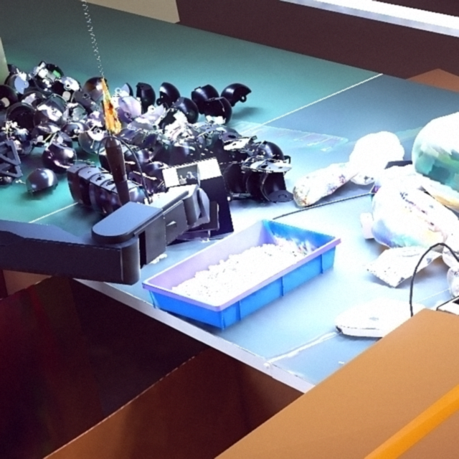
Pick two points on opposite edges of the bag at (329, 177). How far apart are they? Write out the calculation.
Physical size: about 17.2 cm
Endpoints: (293, 197), (356, 163)
Size in pixels = sqrt((356 - 293)^2 + (197 - 163)^2) = 72 px
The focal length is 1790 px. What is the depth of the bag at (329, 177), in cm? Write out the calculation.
Distance from the camera = focal length * physical size / size in pixels = 1790 * 17.2 / 72 = 427.6 cm
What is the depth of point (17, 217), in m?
4.46
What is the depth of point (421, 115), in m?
4.59
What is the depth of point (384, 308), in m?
3.57
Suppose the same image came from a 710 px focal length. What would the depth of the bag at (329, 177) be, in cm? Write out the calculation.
Distance from the camera = focal length * physical size / size in pixels = 710 * 17.2 / 72 = 169.6 cm
